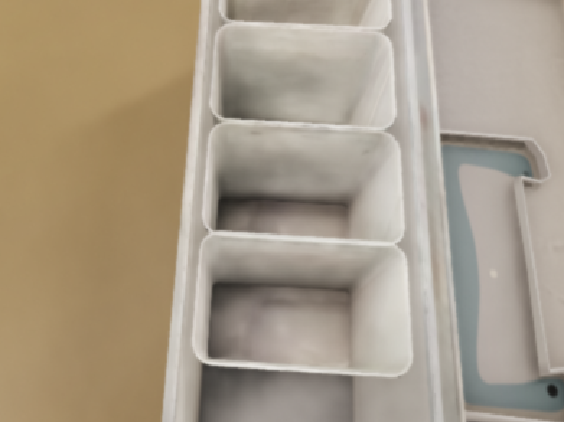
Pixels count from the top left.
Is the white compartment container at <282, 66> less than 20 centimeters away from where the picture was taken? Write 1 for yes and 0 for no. 0
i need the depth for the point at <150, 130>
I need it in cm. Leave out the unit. 34.3
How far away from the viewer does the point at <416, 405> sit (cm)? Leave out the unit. 22.3
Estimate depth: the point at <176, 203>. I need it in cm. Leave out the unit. 32.9
